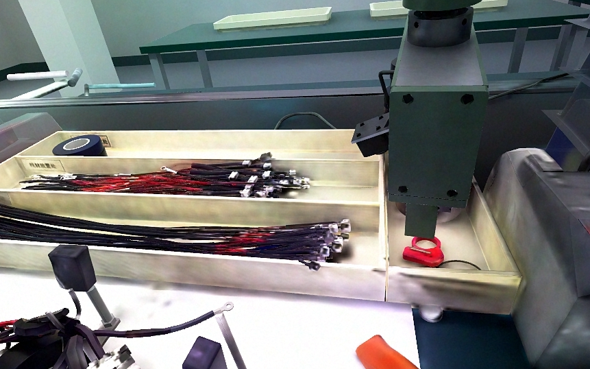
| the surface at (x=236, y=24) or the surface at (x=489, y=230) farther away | surface at (x=236, y=24) |
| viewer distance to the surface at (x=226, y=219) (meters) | 0.448 |
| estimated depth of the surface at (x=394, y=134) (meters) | 0.181 |
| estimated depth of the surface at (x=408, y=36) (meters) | 0.215 |
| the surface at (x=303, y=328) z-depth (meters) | 0.316 |
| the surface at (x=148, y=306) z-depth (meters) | 0.352 |
